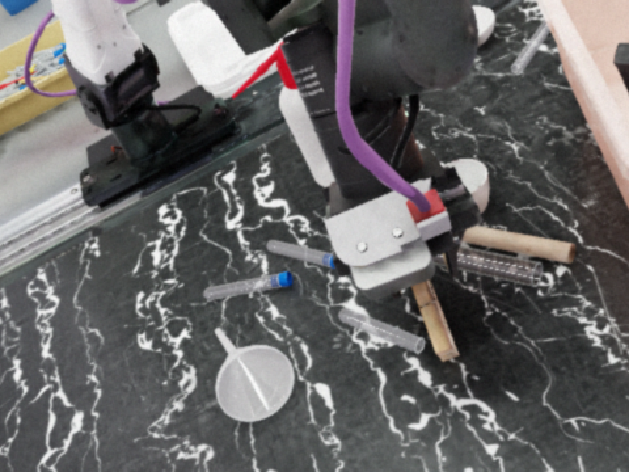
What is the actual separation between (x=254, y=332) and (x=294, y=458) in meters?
0.13

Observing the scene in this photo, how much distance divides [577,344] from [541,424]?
0.06 meters

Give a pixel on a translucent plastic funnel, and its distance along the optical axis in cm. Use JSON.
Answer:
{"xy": [239, 384], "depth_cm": 54.1}

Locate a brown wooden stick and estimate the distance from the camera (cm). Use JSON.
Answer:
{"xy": [515, 244], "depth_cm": 53.8}

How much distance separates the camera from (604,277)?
1.660 feet

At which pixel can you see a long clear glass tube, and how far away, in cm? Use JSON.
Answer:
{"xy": [530, 275], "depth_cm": 51.0}

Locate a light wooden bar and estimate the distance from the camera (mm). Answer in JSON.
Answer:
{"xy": [422, 295], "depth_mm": 520}

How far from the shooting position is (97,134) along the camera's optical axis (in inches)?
37.23

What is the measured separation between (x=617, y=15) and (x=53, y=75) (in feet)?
2.51

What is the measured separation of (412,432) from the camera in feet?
1.56

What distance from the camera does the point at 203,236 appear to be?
2.313ft

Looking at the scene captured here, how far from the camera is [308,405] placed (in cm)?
52.0

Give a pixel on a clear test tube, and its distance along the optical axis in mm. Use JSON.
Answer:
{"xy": [376, 327], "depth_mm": 532}

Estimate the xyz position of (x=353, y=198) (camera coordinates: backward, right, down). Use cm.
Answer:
(-44.4, 2.4, -2.4)

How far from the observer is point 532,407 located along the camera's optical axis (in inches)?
18.06

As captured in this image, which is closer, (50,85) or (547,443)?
(547,443)

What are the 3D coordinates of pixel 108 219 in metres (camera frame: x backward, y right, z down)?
(-0.806, -0.242, -0.019)

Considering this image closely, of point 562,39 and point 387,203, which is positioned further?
point 562,39

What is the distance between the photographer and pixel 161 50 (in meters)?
1.06

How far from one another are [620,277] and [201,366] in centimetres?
33.1

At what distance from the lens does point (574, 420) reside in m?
0.44

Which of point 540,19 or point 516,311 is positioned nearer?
point 516,311
